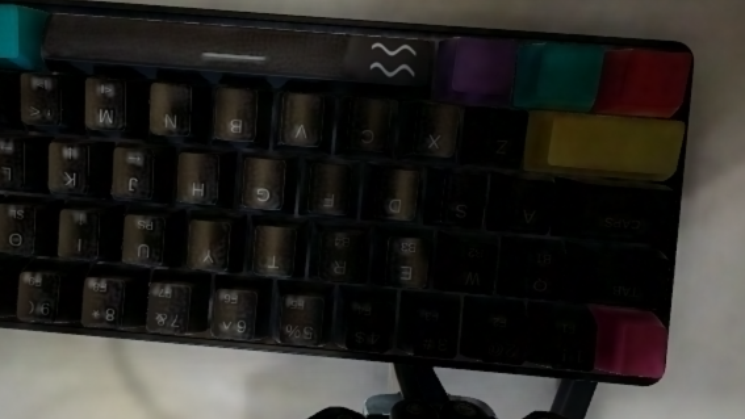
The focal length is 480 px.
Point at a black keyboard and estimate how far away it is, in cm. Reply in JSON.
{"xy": [418, 138], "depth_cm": 13.7}
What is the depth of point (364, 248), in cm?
13.9
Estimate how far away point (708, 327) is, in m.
0.172
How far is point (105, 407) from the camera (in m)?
0.182
